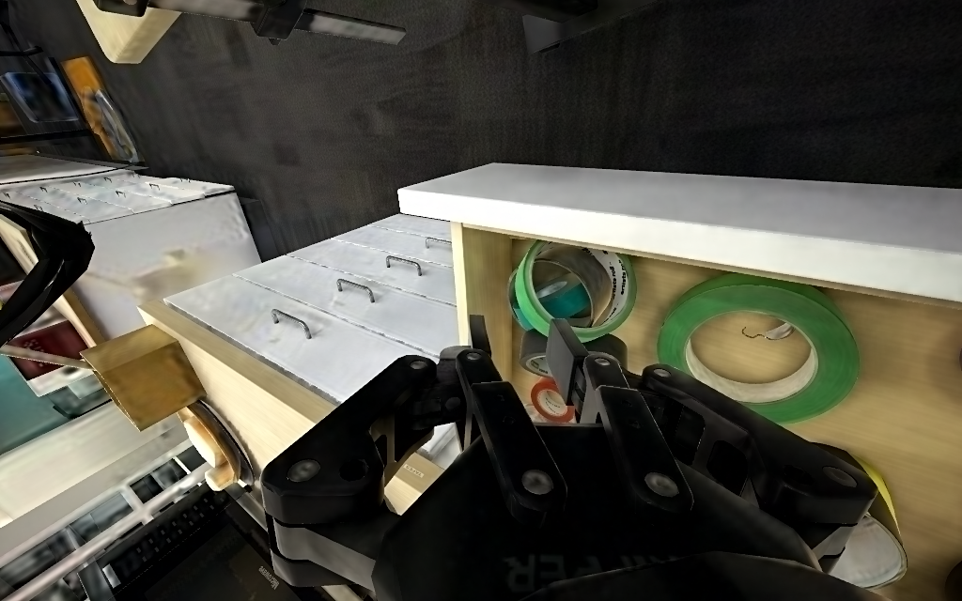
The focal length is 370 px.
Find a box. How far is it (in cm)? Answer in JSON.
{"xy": [133, 378], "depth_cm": 64.4}
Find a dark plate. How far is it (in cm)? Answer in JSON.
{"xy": [246, 477], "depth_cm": 83.9}
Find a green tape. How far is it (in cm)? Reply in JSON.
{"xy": [622, 274], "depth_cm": 29.6}
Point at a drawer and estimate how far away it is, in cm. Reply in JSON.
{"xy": [394, 306], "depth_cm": 72.5}
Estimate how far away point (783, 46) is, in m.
0.709
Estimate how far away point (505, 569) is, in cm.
6.2
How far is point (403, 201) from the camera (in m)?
0.286
